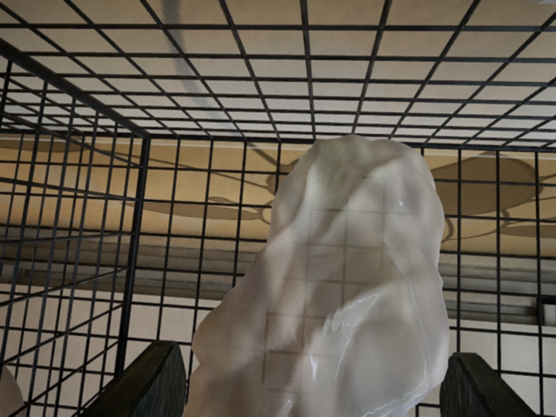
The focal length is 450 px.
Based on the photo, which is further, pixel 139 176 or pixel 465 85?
pixel 139 176

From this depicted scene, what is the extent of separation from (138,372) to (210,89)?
5.5cm

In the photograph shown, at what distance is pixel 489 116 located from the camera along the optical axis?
3.64 inches

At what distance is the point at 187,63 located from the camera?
0.241 feet

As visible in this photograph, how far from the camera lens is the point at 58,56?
0.240 ft

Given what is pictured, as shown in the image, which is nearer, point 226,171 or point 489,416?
point 489,416

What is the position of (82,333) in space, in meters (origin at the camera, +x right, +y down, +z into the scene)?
(-0.054, 0.034, 0.124)

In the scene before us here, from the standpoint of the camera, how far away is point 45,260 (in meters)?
0.128

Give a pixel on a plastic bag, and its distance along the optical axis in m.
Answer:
(292,312), 0.085 m

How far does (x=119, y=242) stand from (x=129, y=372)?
0.041 m

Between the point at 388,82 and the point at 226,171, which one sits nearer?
the point at 388,82

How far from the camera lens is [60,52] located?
73 mm

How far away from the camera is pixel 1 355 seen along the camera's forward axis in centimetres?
7.5

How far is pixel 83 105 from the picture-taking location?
103mm

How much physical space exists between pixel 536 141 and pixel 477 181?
0.017 metres

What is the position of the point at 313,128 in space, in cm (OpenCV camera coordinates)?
(0.9, -1.9, 11.0)

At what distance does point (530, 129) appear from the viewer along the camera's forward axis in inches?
3.96
